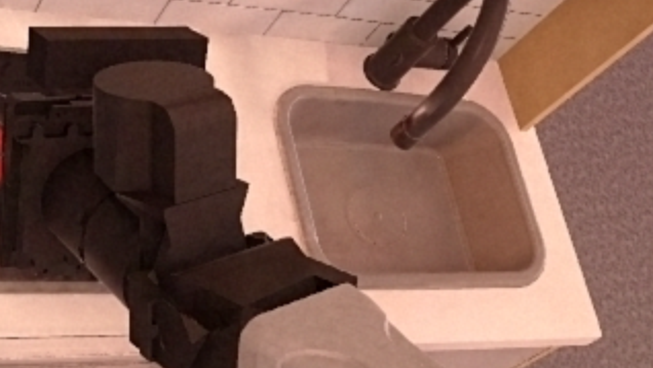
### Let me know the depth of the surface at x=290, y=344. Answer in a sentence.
The surface at x=290, y=344 appears at a camera distance of 48.8 cm.

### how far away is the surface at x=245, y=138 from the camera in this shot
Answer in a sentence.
The camera sees the surface at x=245, y=138 at a depth of 96.0 cm.

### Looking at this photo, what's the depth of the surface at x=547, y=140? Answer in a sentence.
Along the camera's viewing axis, the surface at x=547, y=140 is 213.9 cm out.

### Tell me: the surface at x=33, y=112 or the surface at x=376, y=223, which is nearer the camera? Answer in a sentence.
From the camera's viewpoint, the closer of the surface at x=33, y=112 and the surface at x=376, y=223 is the surface at x=33, y=112.

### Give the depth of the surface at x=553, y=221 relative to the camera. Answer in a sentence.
The surface at x=553, y=221 appears at a camera distance of 109.2 cm.

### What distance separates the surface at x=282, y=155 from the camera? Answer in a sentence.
The distance from the camera to the surface at x=282, y=155 is 96.8 cm.

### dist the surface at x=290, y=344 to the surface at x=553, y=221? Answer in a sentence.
The distance of the surface at x=290, y=344 from the surface at x=553, y=221 is about 64.2 cm.

